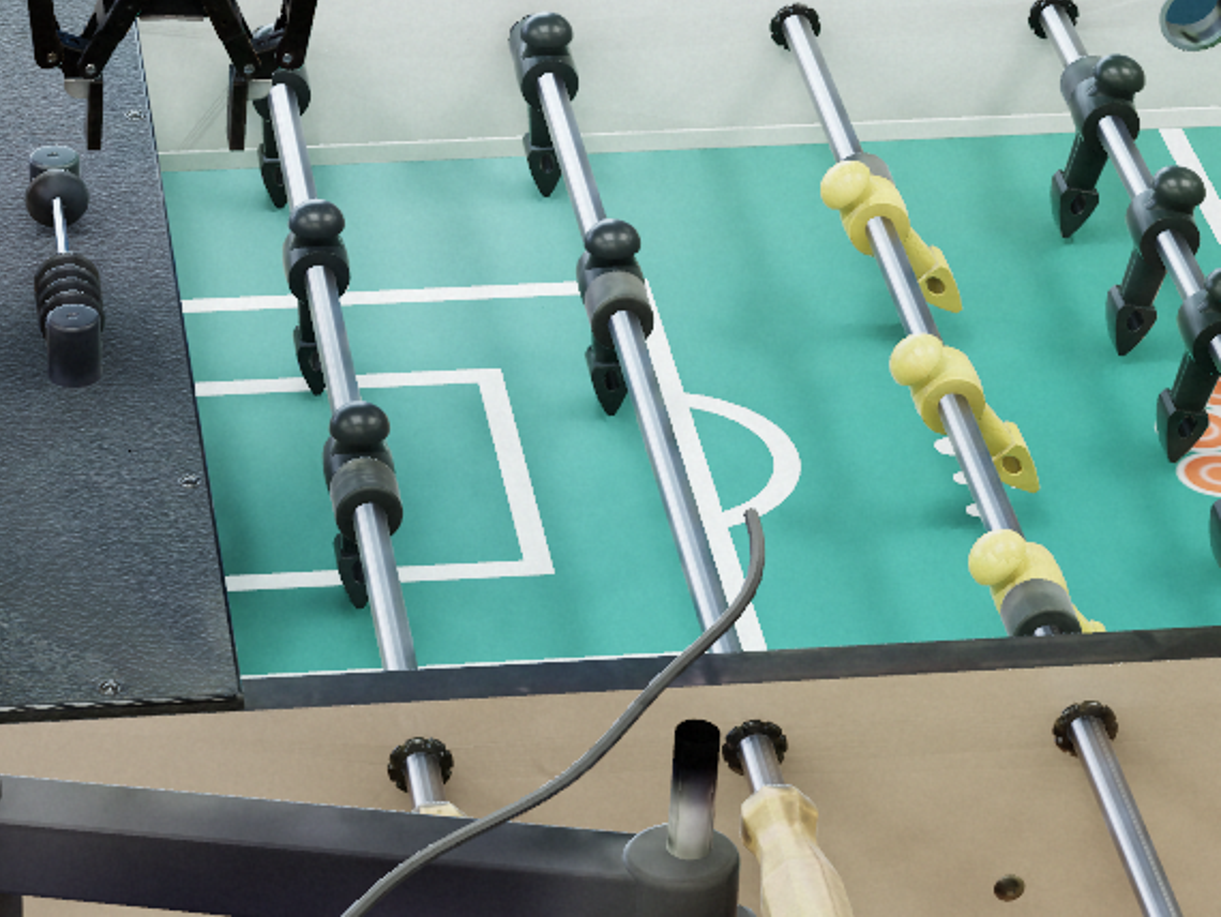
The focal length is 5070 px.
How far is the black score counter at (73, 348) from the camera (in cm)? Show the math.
Physical size ≈ 4.0 cm
Endpoints: (73, 304), (73, 387)
Apparent size = 387 - 304 = 83 px
Distance = focal length × physical size / apparent size = 5070 × 4.0 / 83 = 244.3 cm
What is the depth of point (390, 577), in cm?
234.7
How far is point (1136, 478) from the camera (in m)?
2.590
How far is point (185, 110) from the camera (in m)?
2.854
